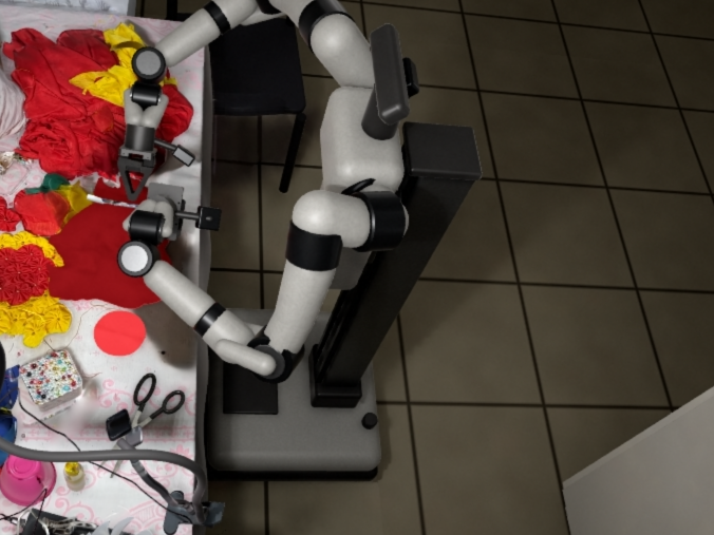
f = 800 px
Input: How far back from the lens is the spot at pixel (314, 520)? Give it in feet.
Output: 7.3 ft
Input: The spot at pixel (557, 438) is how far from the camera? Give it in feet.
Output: 8.3 ft
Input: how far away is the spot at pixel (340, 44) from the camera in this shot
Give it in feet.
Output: 4.3 ft
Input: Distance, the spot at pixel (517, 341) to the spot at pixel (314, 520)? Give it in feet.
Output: 3.0 ft
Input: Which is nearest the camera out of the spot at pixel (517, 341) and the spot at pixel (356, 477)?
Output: the spot at pixel (356, 477)
